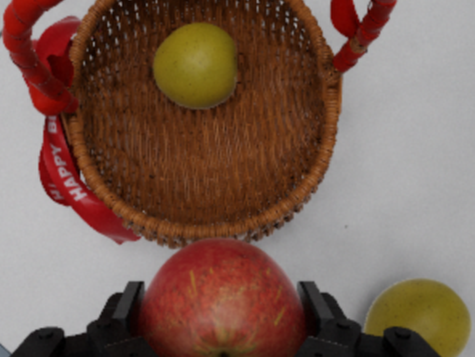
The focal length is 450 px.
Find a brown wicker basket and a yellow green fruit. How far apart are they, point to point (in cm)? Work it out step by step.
Brown wicker basket: pixel (204, 160), depth ≈ 34.9 cm
Yellow green fruit: pixel (177, 68), depth ≈ 30.0 cm
Difference in the image plane ≈ 5.9 cm
Depth difference = 34.9 - 30.0 = 4.9 cm
Distance = sqrt(difference in the image plane^2 + depth difference^2) = sqrt(5.9^2 + 4.9^2) = 7.7 cm
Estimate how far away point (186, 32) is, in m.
0.302
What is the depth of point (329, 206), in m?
0.345
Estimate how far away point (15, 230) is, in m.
0.354
